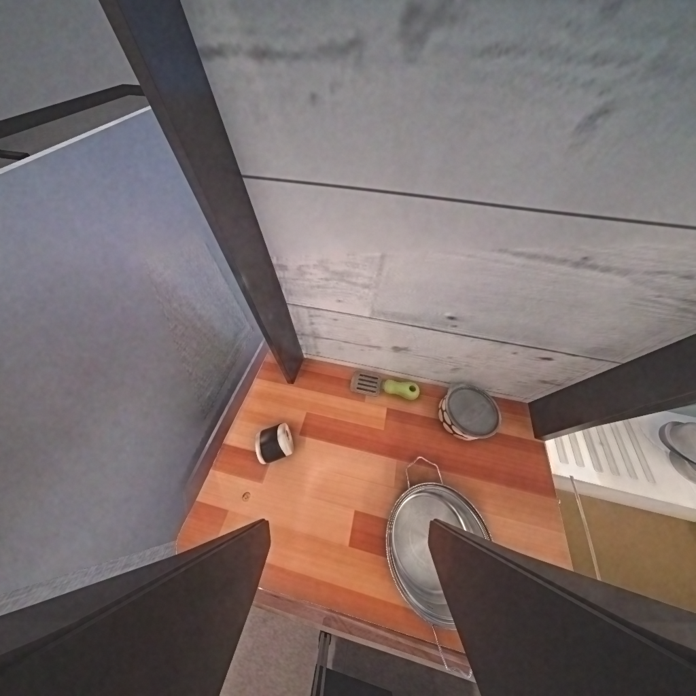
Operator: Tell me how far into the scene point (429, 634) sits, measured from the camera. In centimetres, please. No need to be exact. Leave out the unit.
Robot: 19
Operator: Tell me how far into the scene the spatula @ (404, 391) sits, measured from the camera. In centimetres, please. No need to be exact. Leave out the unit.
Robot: 29
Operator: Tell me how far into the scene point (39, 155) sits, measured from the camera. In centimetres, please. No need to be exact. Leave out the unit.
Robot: 17
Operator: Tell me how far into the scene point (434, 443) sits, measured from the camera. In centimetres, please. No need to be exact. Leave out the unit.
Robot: 27
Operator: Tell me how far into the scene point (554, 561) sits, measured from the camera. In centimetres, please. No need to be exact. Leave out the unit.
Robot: 21
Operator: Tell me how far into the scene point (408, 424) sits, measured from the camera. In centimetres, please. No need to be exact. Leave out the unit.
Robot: 28
